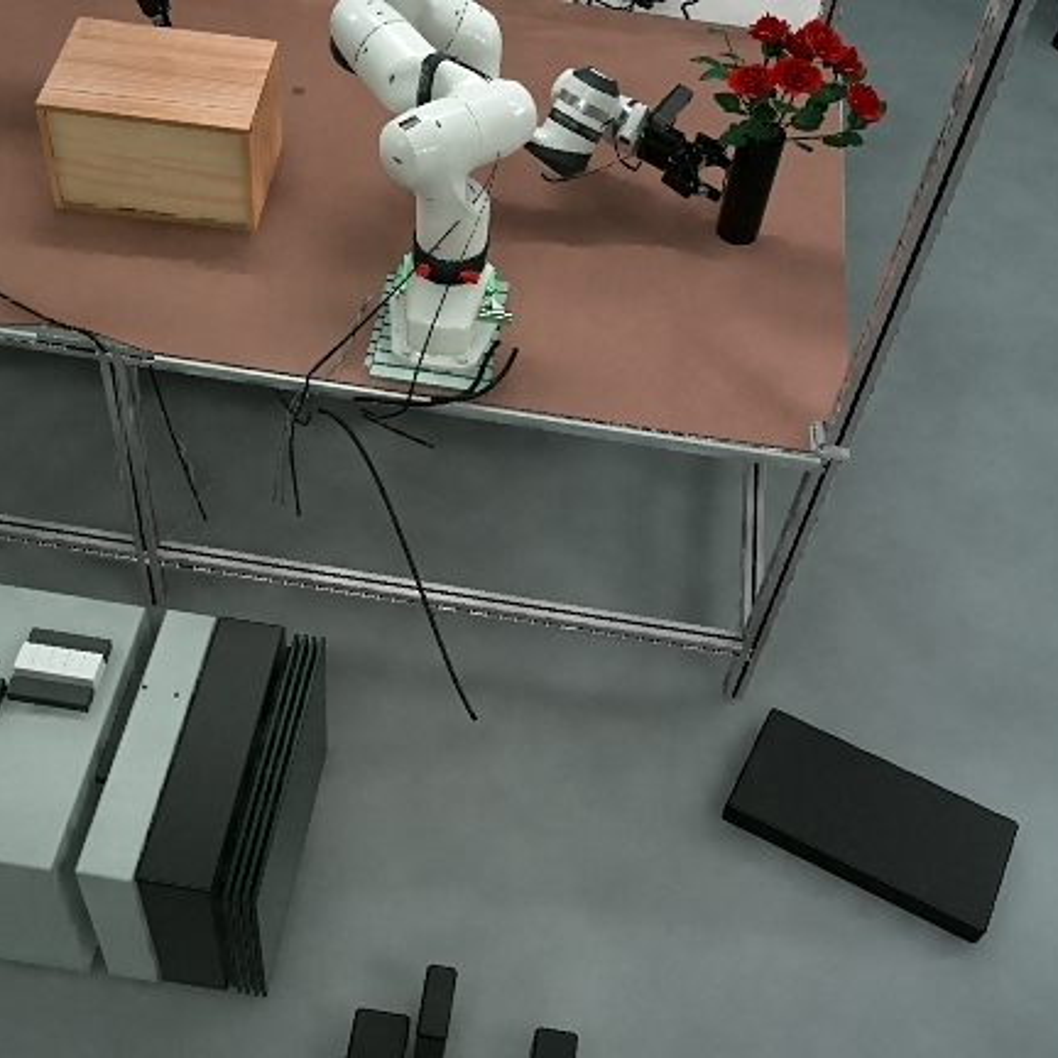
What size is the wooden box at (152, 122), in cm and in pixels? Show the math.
Physical size ≈ 42.0 cm
Edge pixels: (36, 108), (281, 138)
Size in the image = √((281 − 36)² + (138 − 108)²) = 247 px
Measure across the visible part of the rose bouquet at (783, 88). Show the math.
Physical size ≈ 23.2 cm
Edge pixels: (722, 108), (861, 63)
Size in the image = √((861 − 722)² + (108 − 63)²) = 146 px
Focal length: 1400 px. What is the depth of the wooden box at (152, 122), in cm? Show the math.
Distance from the camera = focal length × physical size / size in the image = 1400 × 42.0 / 247 = 238.1 cm
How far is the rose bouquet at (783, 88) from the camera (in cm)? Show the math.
Distance from the camera = focal length × physical size / size in the image = 1400 × 23.2 / 146 = 222.5 cm
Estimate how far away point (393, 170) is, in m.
1.995
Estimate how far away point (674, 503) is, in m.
3.104
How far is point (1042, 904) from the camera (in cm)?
257.0
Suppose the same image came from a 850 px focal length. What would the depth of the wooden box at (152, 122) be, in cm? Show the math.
Distance from the camera = focal length × physical size / size in the image = 850 × 42.0 / 247 = 144.5 cm
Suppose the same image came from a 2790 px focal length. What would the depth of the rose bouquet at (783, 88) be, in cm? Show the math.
Distance from the camera = focal length × physical size / size in the image = 2790 × 23.2 / 146 = 443.3 cm
